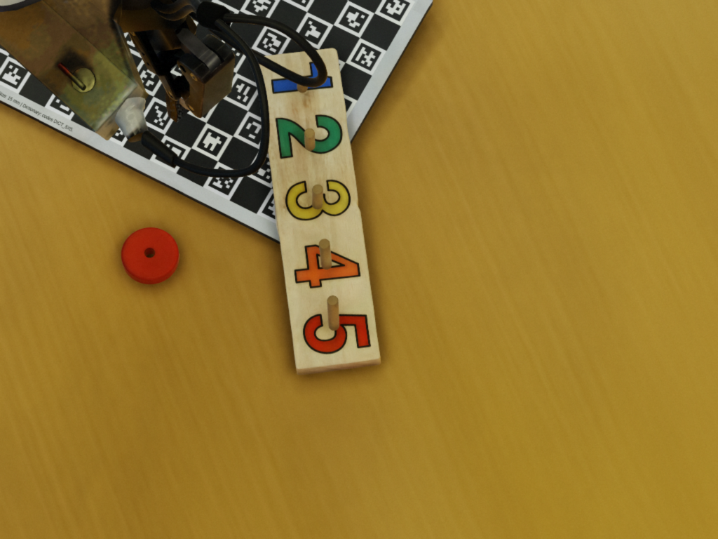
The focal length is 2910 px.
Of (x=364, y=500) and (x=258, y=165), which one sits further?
(x=364, y=500)

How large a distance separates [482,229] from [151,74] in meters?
0.242

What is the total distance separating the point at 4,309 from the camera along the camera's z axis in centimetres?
186.1

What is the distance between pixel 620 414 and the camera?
183.3cm

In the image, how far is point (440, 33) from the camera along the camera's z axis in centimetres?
194.1

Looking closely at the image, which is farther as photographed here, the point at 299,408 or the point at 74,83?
the point at 299,408

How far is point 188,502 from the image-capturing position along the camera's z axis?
1.809m

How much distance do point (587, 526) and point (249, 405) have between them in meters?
0.225

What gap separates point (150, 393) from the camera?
6.030 feet

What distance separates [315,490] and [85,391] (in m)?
0.160

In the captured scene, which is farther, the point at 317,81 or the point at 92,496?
the point at 92,496

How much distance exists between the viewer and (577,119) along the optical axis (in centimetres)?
191.5

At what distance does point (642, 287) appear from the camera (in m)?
1.868

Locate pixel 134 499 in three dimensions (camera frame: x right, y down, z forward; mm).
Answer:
(-140, 143, 1810)

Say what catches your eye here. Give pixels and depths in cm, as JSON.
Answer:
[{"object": "red disc", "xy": [144, 241], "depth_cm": 186.8}]

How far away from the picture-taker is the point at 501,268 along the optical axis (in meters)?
1.873

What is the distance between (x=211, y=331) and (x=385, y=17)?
24.4 centimetres

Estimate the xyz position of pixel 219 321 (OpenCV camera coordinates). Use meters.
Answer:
(-0.089, 0.033, 1.858)
